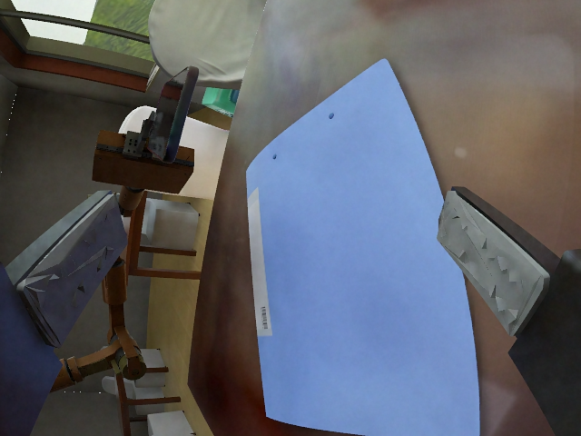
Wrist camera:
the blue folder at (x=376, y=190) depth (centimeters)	23
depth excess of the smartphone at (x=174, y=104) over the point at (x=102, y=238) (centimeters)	19
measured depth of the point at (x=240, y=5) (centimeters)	78
